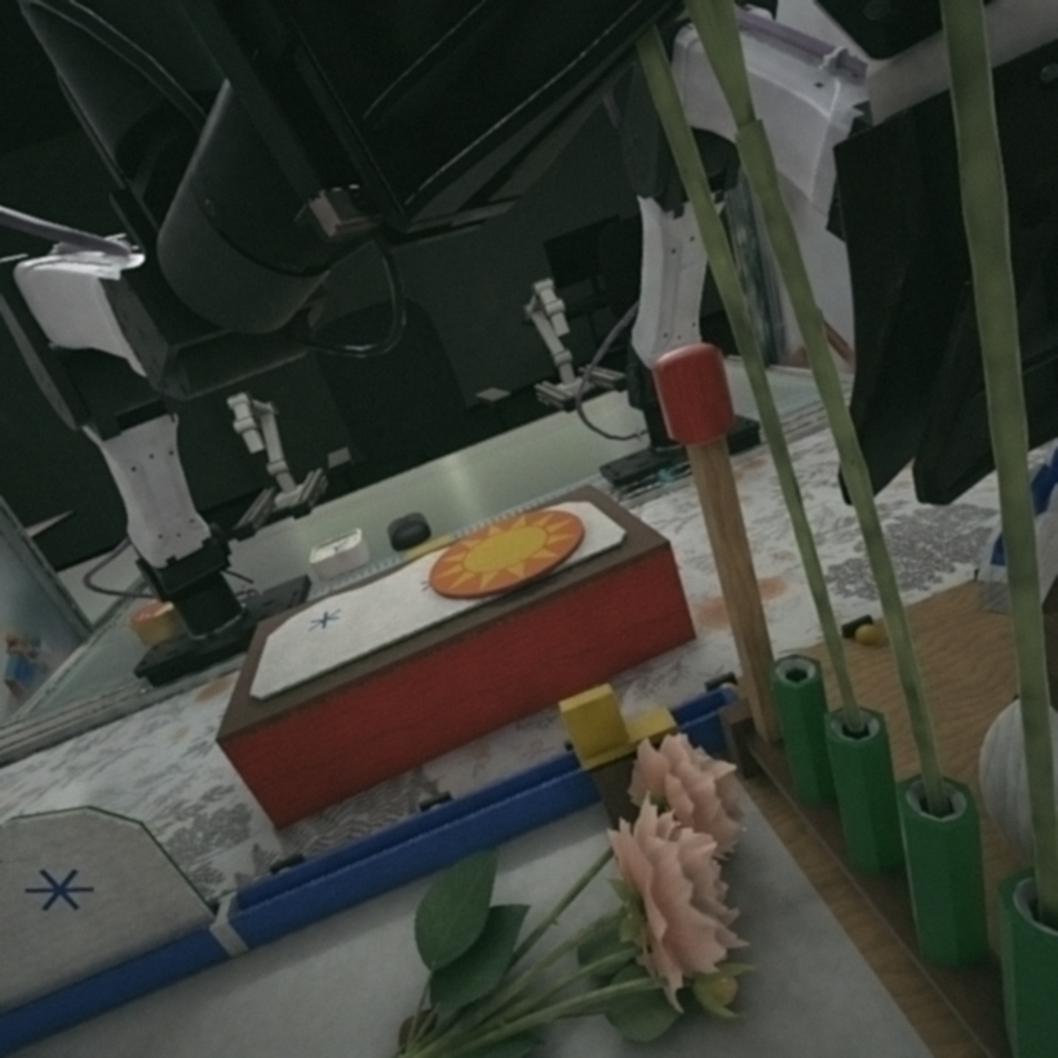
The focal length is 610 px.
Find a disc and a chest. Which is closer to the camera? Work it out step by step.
Disc: at (528, 547), depth ≈ 47.4 cm
Chest: at (475, 678), depth ≈ 42.6 cm
Comparison: 42.6 < 47.4
Answer: chest
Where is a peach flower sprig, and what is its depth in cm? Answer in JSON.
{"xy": [690, 925], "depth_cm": 22.5}
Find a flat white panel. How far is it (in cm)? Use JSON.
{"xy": [378, 619], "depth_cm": 46.1}
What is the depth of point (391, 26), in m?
0.162
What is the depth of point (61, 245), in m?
0.399
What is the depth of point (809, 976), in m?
0.236
